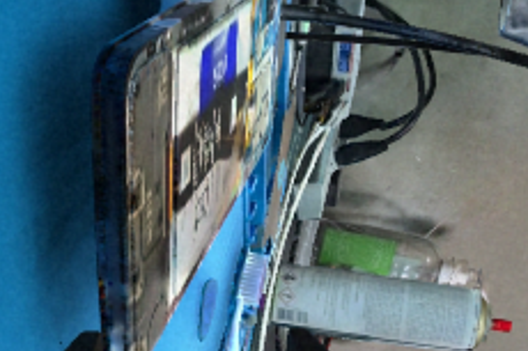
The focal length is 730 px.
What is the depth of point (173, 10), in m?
0.155
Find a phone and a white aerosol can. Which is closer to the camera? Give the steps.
Phone: at (152, 152), depth ≈ 14.1 cm
White aerosol can: at (416, 306), depth ≈ 53.1 cm
Comparison: 14.1 < 53.1
Answer: phone
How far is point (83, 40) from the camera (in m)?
0.158
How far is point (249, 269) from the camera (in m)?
0.383
